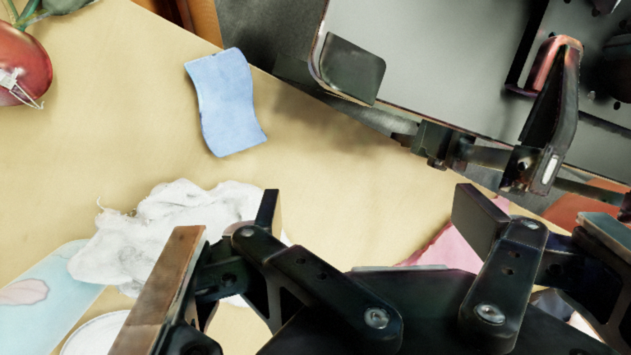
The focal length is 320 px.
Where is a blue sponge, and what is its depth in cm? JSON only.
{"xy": [220, 85], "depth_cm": 34.7}
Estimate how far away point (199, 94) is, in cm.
34.6
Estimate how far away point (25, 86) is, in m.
0.294
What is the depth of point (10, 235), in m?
0.368
